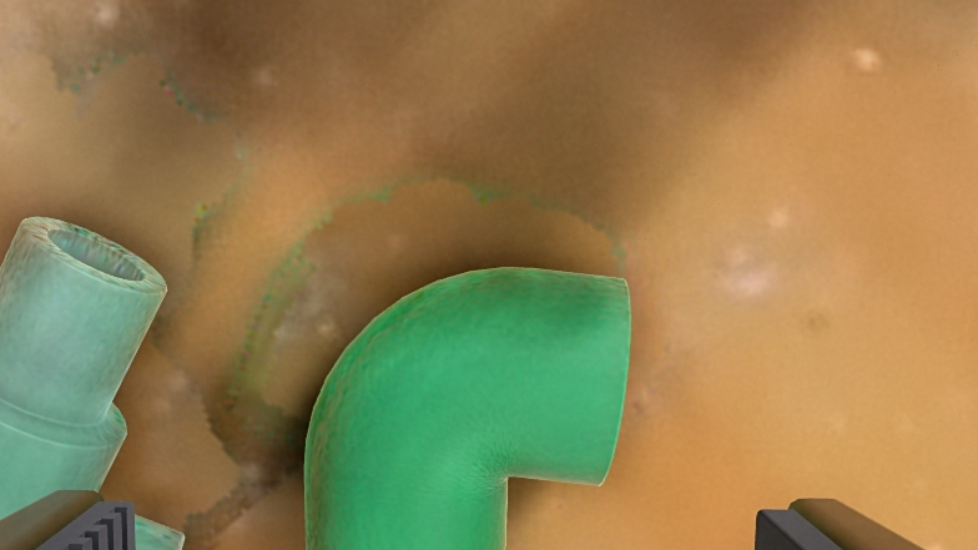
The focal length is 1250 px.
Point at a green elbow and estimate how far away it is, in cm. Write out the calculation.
Position in the image: (503, 400)
Edge pixels: (310, 418), (618, 436)
Size in pixels = sqrt((618 - 310)**2 + (436 - 418)**2) = 309 px
Actual size ~ 3.9 cm
Depth = focal length * actual size / size in pixels = 1250 * 3.9 / 309 = 15.8 cm
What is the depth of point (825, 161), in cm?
17.0
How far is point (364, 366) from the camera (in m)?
0.16
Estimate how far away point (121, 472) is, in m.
0.18
